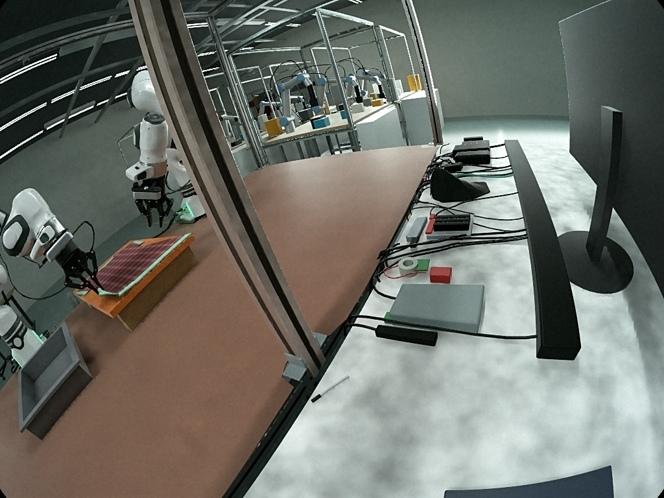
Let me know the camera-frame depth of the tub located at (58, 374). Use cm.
51.4
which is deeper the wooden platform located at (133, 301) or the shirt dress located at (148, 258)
shirt dress
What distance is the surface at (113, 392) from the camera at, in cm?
44.2
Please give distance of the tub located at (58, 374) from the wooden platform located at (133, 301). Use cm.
40.8
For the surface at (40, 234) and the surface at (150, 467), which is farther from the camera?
surface at (40, 234)
